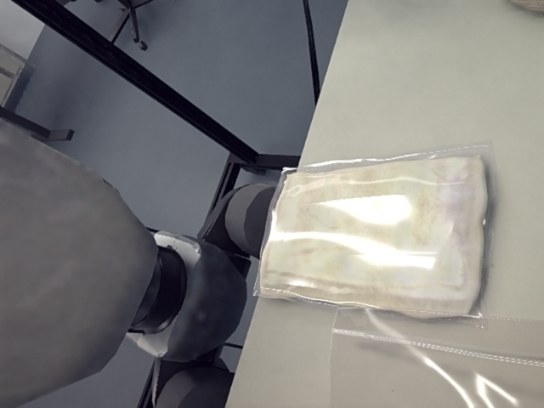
Depth check: is the surface at (291, 163) in front of the pale yellow folded cloth at (389, 219) from the camera's point of view? (yes/no)
=> No
Depth check: is the surface at (35, 313) in front of the surface at (290, 164) from the camera's point of view? (yes/no)
=> Yes
Depth check: is the surface at (16, 201) in front of the surface at (240, 136) from the camera's point of view? (yes/no)
=> Yes
I'm wondering how far the pale yellow folded cloth at (389, 219) is from the surface at (291, 163). [m]
=> Around 0.950 m
